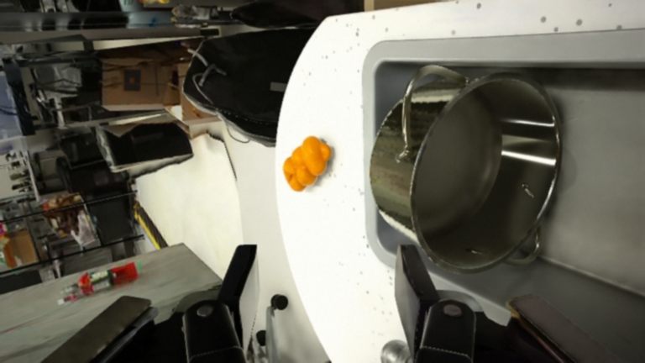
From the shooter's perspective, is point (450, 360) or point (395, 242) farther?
point (395, 242)

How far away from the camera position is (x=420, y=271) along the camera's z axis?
138mm

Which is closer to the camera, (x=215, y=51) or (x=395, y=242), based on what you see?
(x=395, y=242)

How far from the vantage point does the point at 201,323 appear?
0.110m

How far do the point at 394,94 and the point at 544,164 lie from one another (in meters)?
0.125

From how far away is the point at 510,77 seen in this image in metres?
0.263

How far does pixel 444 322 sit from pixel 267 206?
71.02 inches

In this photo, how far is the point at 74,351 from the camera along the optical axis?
3.74 inches

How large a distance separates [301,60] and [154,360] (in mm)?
357

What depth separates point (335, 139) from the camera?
16.08 inches

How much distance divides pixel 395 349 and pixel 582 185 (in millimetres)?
175

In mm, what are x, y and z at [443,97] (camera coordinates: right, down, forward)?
(72, -50, 262)

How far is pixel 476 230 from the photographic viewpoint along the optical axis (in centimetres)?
33.3

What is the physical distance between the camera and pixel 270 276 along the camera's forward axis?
6.644 feet

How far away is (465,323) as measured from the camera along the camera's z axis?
4.31 inches

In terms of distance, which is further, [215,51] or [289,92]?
[215,51]

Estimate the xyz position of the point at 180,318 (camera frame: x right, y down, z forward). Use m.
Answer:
(-0.039, 0.038, 0.121)
